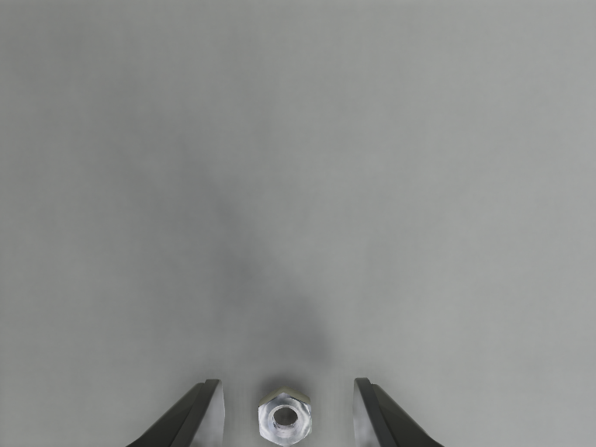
Q1. i need the depth for point <188, 84>
1. 15.2 cm
2. 28.1 cm
A1. 1. 15.2 cm

Q2. Depth of the hex nut at <287, 440> from the viewer?
1. 11.3 cm
2. 7.9 cm
3. 16.1 cm
A2. 3. 16.1 cm

Q3. Where along the depth axis is point <129, 382>, counting from the camera?
1. 16.4 cm
2. 10.2 cm
A3. 1. 16.4 cm

Q4. Estimate the distance between the camera and point <306, 59>.
1. 15.1 cm
2. 22.8 cm
3. 6.6 cm
4. 9.9 cm
A4. 1. 15.1 cm

Q5. What's the depth of point <317, 331> in this frame?
1. 5.5 cm
2. 9.4 cm
3. 16.2 cm
4. 27.7 cm
A5. 3. 16.2 cm

Q6. From this vantage point, how far off is point <164, 247>?
1. 6.7 cm
2. 10.3 cm
3. 24.3 cm
4. 15.8 cm
A6. 4. 15.8 cm

Q7. Looking at this photo, what's the depth of point <18, 42>?
1. 9.4 cm
2. 5.9 cm
3. 15.1 cm
A7. 3. 15.1 cm

Q8. What is the depth value of point <429, 143>?
1. 8.2 cm
2. 4.4 cm
3. 15.3 cm
A8. 3. 15.3 cm

